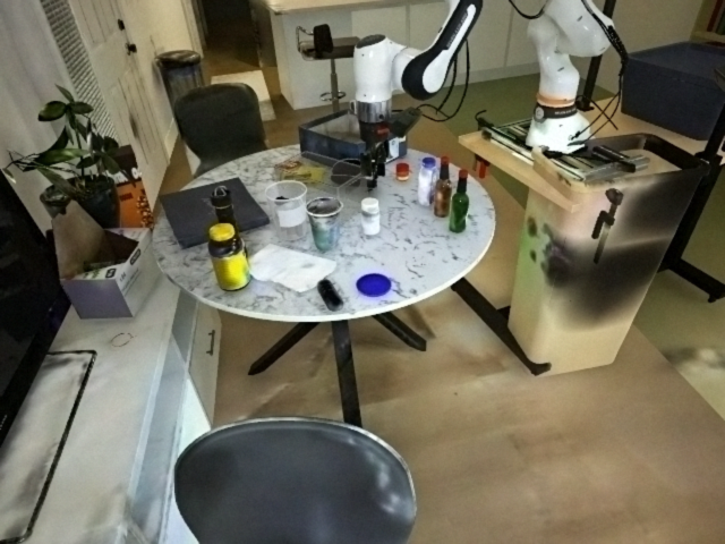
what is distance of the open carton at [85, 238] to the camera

1.32 m.

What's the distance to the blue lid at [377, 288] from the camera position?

1.14 m.

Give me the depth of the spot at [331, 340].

2.01 m.

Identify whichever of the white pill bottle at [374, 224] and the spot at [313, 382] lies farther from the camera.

The spot at [313, 382].

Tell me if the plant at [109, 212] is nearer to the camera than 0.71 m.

No.

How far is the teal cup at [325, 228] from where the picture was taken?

1.22 m.

